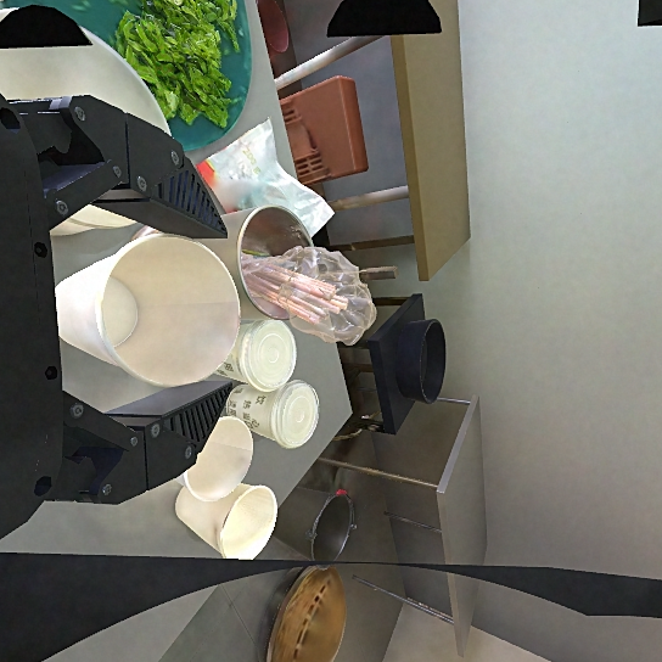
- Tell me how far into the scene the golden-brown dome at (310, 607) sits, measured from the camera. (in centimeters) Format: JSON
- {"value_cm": 161.0}
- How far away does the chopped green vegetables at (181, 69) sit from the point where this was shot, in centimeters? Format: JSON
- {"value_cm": 37.7}
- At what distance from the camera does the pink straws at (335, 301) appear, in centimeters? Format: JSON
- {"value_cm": 27.4}
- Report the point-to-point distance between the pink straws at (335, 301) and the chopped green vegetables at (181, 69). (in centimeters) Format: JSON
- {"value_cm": 30.6}
